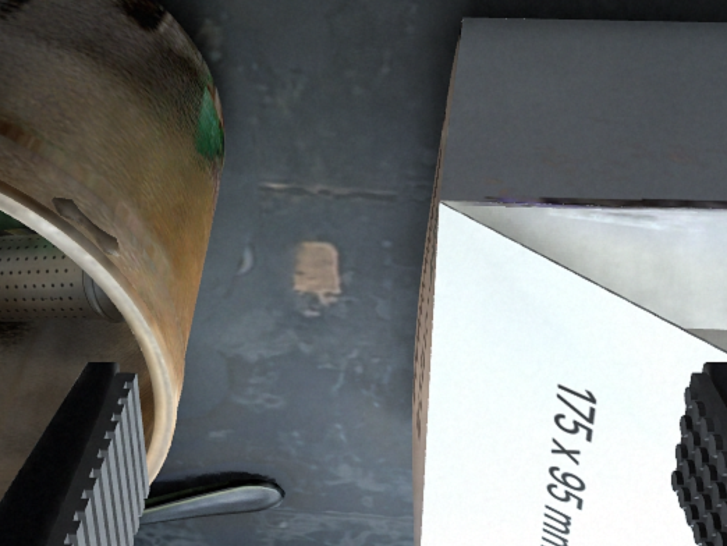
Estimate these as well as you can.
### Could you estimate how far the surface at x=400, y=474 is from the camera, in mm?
480 mm

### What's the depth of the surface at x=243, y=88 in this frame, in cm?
35.9 cm

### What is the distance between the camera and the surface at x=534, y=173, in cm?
26.8 cm

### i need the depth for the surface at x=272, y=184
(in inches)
15.1 in

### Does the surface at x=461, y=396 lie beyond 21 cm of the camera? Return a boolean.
True

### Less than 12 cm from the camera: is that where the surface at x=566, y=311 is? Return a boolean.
False

